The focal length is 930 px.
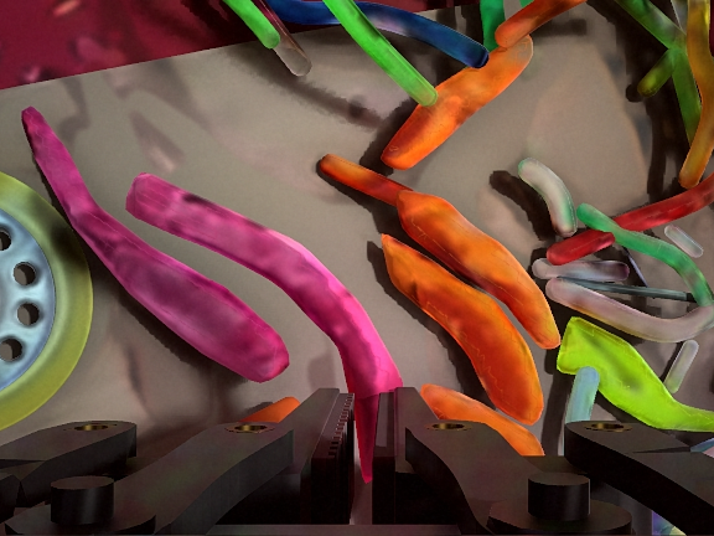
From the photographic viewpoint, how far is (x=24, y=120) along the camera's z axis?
234mm

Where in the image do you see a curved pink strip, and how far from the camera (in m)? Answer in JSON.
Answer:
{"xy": [280, 268], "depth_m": 0.192}

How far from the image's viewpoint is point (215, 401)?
0.244 m

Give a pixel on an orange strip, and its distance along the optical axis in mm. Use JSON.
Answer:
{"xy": [453, 233], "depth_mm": 250}

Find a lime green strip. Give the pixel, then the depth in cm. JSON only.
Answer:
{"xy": [651, 408], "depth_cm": 27.1}

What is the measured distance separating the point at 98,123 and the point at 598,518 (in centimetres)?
20.1

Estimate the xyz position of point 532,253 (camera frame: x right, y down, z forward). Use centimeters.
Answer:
(5.2, -0.4, 27.5)

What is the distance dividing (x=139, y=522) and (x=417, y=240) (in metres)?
0.190

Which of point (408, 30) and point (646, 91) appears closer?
point (408, 30)

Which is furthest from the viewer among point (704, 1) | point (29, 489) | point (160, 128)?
point (704, 1)

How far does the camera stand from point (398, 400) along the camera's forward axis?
17.3cm

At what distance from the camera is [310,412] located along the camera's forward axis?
159 millimetres

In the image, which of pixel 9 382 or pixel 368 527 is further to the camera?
pixel 9 382

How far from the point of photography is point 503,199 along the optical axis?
0.897 feet

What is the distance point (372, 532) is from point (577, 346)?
19.4 centimetres

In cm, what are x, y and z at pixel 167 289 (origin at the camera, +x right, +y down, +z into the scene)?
(-4.7, 0.5, 23.2)

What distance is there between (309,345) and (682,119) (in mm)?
143

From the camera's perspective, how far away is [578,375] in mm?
266

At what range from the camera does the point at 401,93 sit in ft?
0.873

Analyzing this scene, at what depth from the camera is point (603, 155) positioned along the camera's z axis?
0.934 feet
